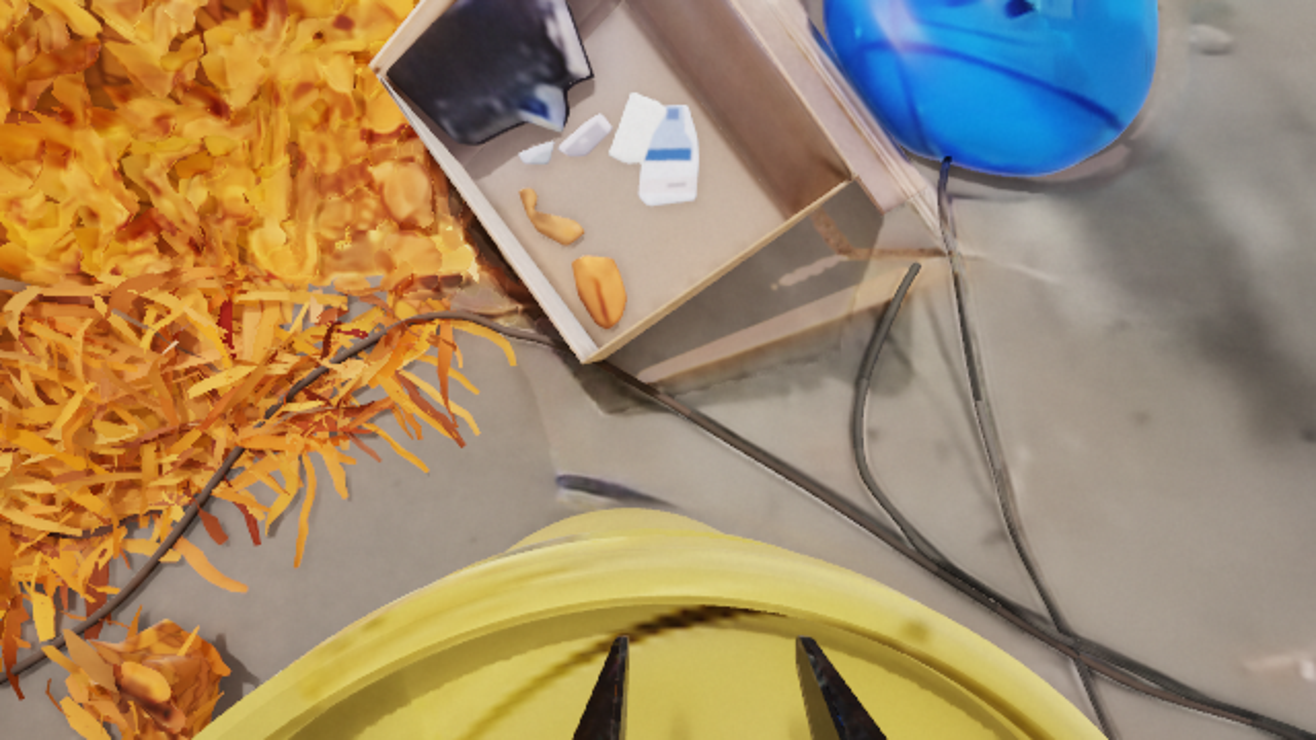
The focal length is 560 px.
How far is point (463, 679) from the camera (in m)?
0.16
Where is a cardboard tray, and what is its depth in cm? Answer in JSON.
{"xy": [800, 120], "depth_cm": 33.9}
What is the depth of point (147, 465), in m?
0.40
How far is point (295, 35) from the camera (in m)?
0.43
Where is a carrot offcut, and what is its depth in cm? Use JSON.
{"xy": [552, 227], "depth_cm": 44.0}
